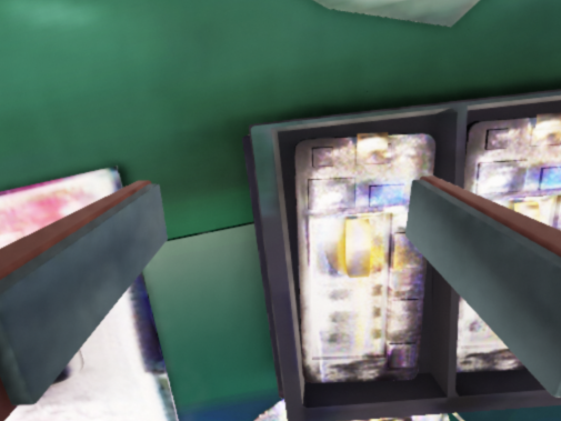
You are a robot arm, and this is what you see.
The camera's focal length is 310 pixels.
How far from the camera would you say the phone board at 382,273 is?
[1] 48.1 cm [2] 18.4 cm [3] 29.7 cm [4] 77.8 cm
2
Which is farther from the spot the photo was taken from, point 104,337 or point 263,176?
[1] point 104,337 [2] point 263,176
1
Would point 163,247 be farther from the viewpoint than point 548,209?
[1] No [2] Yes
2
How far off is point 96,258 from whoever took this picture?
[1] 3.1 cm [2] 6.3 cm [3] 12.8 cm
2
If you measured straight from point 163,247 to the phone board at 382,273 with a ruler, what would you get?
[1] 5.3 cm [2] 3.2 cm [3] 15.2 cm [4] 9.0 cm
3
